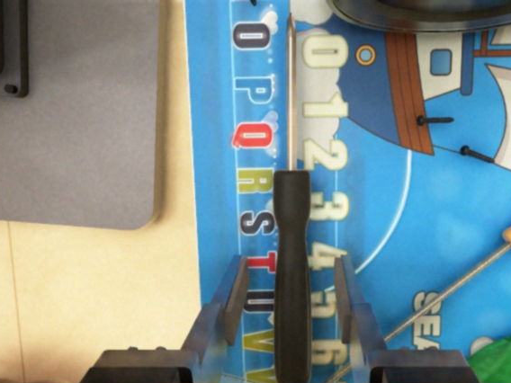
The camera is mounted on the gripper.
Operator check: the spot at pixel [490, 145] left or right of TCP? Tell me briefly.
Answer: Right, as far as I can tell.
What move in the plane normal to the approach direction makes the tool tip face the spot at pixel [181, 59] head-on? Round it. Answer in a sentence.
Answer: Correction is 0.14 m to the left and 0.10 m up.
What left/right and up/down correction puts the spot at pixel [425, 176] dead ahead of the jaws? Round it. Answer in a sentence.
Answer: Jog 0.07 m to the right and 0.04 m up.
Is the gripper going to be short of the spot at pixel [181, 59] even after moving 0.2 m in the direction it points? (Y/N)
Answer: Y
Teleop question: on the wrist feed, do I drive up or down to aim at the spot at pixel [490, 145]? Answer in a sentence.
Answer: Move the hand up.
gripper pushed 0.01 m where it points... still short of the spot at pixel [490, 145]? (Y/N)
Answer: Y
